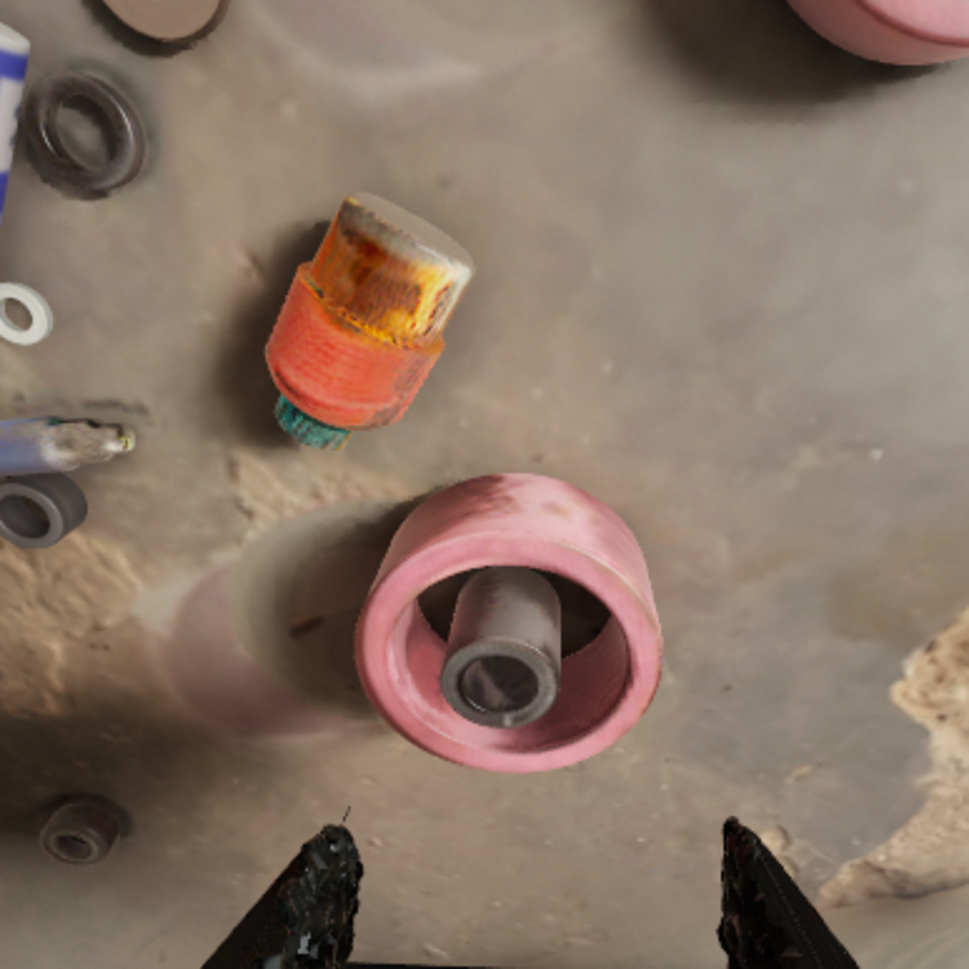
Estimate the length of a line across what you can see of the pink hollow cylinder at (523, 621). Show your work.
Real size ~ 6.7 cm
Endpoints: (356, 658), (650, 593)
Size in the image = sqrt((650 - 356)**2 + (658 - 593)**2) = 301 px
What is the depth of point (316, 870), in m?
0.084
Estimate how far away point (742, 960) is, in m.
0.085
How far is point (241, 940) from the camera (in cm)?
7.3
